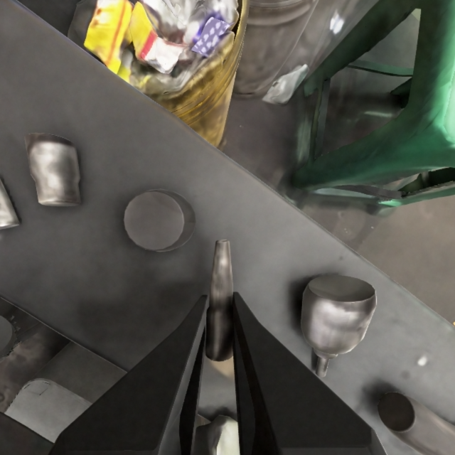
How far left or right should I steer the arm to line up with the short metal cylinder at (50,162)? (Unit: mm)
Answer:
94 mm left.
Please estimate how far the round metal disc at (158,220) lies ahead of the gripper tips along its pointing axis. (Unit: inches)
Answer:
Approximately 1.1 in.
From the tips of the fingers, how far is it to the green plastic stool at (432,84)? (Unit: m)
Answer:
Approximately 0.387 m.
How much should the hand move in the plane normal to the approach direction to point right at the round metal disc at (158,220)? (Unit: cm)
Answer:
3.7 cm left, 3.8 cm up.
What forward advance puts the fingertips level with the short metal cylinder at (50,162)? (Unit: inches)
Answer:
Approximately 1.3 in.
